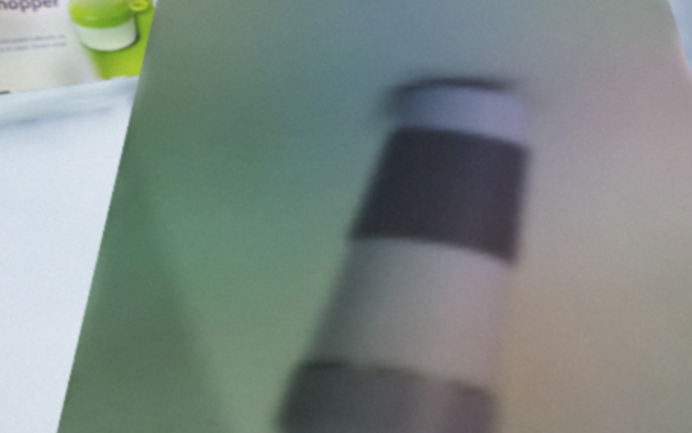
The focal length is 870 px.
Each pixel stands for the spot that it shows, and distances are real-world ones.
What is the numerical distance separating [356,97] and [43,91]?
0.48m

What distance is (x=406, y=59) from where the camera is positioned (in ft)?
0.37

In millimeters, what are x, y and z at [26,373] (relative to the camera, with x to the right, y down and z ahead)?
(-217, 107, 621)

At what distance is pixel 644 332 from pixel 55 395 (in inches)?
23.74

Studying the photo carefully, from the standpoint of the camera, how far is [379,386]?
85 millimetres

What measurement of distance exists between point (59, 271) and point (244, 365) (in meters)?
0.58

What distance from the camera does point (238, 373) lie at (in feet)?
0.29

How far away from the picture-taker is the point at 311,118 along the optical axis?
108 mm

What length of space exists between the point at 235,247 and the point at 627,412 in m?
0.04

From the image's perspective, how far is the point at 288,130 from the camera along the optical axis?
107 mm

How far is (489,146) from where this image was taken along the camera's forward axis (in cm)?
10.3

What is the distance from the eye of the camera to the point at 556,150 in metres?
0.10

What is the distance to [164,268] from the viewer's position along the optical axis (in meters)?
0.10

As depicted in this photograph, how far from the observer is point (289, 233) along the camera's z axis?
0.320 feet

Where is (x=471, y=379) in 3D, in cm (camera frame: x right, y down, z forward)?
(1.2, 1.6, 8.5)

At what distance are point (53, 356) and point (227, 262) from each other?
57.7 centimetres

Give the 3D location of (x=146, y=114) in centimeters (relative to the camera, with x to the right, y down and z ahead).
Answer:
(-2.4, -1.3, 10.9)

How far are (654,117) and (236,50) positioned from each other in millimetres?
54
